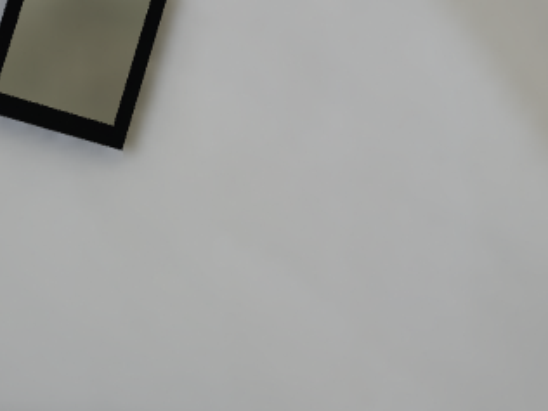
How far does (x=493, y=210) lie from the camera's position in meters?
0.155

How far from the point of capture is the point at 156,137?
14.3 centimetres

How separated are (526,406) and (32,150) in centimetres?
10.0

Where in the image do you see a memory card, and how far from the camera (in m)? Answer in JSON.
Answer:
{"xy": [111, 23], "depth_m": 0.139}

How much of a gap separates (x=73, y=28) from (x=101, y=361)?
5.5 cm

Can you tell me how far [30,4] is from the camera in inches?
5.38

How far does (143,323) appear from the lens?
0.142 m

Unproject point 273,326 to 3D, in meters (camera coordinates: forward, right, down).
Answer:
(0.146, 0.000, 0.021)

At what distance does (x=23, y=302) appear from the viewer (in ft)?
0.454

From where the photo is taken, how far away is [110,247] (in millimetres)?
141

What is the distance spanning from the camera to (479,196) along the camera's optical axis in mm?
155

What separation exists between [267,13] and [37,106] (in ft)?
0.140

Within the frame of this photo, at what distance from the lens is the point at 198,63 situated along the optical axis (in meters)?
0.145

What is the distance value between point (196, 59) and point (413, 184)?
0.147 ft

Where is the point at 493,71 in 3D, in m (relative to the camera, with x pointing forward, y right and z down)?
(0.156, 0.041, -0.025)
